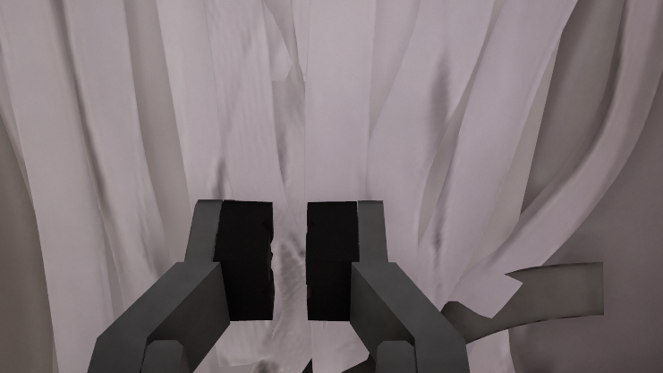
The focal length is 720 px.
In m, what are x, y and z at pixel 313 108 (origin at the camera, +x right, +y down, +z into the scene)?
(-0.003, -0.014, 0.132)

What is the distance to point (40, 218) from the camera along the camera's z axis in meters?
0.143

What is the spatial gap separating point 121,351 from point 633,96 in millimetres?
108

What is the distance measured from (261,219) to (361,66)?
3.3 cm

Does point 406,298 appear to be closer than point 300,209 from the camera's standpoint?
Yes

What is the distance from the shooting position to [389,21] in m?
0.132

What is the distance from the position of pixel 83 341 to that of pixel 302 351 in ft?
0.154

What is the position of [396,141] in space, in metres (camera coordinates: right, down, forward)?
(0.012, -0.008, 0.135)

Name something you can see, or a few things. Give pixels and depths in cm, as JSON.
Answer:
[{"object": "grey strip", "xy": [533, 296], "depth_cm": 15.2}]

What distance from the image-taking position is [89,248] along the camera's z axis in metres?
0.146

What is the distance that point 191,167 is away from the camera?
135 millimetres

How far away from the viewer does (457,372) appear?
0.107 meters

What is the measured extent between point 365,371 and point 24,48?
0.091 m

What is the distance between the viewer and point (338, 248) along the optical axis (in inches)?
5.00

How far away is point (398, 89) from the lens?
0.132 m

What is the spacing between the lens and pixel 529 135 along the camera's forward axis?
0.145 meters
